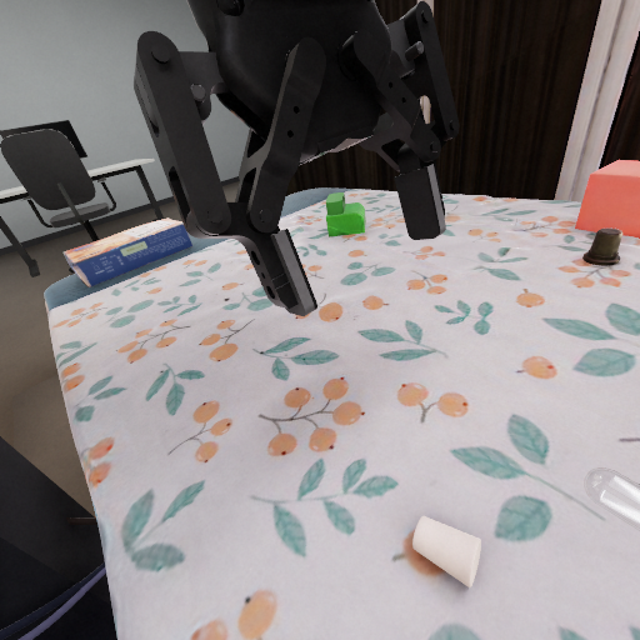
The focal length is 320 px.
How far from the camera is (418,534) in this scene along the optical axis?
15.7cm

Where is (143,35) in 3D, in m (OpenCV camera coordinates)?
(-0.052, -0.083, 0.093)

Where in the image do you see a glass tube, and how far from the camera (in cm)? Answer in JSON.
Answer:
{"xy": [613, 486], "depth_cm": 15.6}

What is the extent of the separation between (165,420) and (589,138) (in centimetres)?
80.6

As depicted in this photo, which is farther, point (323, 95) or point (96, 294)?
point (96, 294)

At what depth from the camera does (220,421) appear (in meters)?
0.258

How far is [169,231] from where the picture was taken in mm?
615

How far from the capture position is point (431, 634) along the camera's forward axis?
0.140 metres

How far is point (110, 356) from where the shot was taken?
1.186ft

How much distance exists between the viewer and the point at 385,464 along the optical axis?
8.06 inches

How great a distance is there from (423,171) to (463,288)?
21.9cm

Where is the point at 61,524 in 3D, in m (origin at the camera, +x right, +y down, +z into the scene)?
(-0.312, 0.247, 0.387)

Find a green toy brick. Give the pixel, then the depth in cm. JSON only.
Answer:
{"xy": [344, 215], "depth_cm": 53.9}

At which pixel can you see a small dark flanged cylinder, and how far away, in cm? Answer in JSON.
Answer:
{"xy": [608, 239], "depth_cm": 33.6}

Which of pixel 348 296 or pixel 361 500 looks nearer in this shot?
pixel 361 500

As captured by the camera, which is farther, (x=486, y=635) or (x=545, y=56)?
(x=545, y=56)

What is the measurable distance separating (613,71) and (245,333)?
2.365ft

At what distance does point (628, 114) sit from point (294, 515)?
0.801m

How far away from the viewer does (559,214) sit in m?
0.475

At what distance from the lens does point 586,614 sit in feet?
0.447

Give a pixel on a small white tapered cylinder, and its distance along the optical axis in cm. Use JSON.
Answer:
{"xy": [431, 536], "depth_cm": 15.4}
